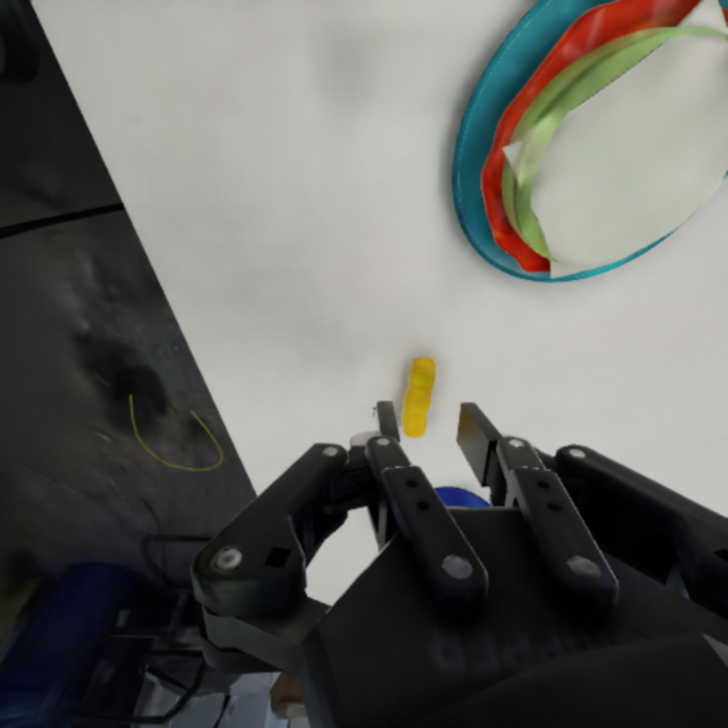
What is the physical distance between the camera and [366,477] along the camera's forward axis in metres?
0.118

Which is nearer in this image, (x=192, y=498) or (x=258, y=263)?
(x=258, y=263)

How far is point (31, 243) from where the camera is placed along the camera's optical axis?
881 millimetres

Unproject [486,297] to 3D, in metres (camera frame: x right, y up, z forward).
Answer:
(0.059, 0.032, 0.169)

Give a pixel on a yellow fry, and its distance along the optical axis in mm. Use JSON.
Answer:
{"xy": [421, 405], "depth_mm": 193}

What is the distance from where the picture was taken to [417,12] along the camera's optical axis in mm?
110

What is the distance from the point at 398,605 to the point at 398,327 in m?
0.128

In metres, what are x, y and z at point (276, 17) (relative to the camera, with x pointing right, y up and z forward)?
(-0.027, 0.109, 0.110)

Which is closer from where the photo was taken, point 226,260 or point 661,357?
point 226,260

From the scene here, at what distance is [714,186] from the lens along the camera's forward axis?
0.114 m

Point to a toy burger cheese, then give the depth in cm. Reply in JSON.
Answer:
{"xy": [653, 175], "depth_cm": 10.9}

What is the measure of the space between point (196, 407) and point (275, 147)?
1.243 m

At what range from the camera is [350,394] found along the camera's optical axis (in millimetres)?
205

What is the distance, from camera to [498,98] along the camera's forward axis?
0.118 m

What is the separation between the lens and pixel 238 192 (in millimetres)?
140

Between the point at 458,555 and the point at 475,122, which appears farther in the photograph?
the point at 475,122

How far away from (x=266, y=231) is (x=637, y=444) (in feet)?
0.863

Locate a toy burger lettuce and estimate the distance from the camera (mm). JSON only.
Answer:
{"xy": [548, 104], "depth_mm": 98}

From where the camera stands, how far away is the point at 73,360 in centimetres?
109.7

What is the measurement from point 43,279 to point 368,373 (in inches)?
45.59
